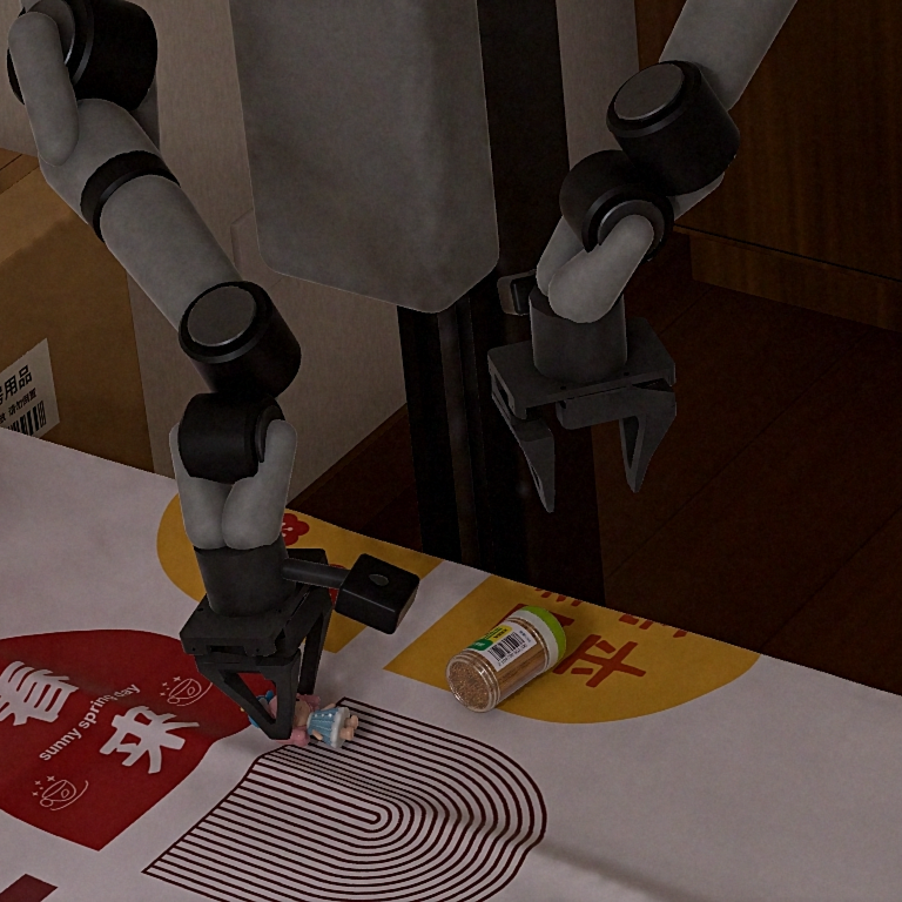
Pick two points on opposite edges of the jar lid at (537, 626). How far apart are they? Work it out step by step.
Actual size ≈ 4.1 cm
Endpoints: (524, 607), (559, 659)
Apparent size = √((559 − 524)² + (659 − 607)²) = 63 px
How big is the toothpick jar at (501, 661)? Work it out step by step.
Actual size ≈ 6.9 cm
Endpoints: (454, 695), (541, 634)
Apparent size = √((541 − 454)² + (695 − 634)²) = 106 px
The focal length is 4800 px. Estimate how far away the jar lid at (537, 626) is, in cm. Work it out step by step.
Depth = focal length × actual size / apparent size = 4800 × 4.1 / 63 = 312.4 cm
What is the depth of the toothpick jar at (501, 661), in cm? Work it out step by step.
Depth = focal length × actual size / apparent size = 4800 × 6.9 / 106 = 312.5 cm
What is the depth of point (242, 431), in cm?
299.3
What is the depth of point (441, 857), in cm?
298.8
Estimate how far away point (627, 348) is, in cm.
292.2
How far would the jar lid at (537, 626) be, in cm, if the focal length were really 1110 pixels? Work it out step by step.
Depth = focal length × actual size / apparent size = 1110 × 4.1 / 63 = 72.2 cm
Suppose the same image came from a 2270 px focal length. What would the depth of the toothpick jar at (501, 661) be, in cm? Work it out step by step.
Depth = focal length × actual size / apparent size = 2270 × 6.9 / 106 = 147.8 cm
